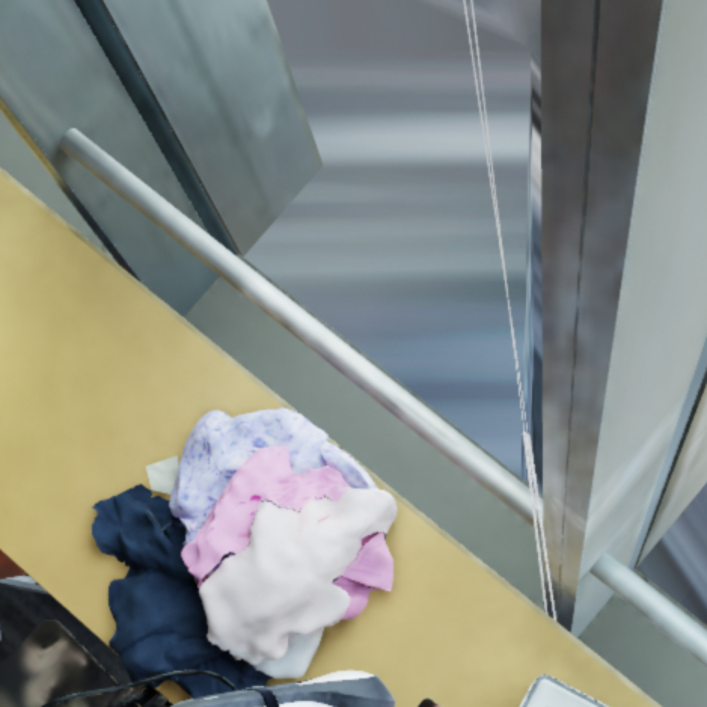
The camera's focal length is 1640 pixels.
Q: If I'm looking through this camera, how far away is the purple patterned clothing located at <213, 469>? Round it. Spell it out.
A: Two hundred forty-three centimetres.
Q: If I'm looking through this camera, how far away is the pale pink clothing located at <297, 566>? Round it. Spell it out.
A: Two hundred thirty-four centimetres.
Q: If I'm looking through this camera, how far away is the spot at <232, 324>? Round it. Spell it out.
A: Three hundred thirty-three centimetres.
